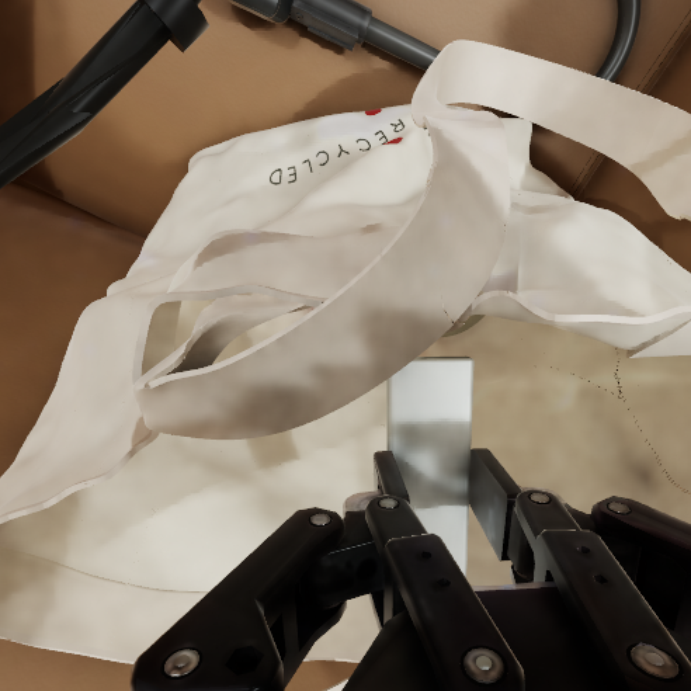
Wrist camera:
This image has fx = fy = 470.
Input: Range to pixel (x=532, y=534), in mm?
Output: 106
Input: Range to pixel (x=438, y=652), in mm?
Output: 67
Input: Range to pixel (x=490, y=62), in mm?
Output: 297
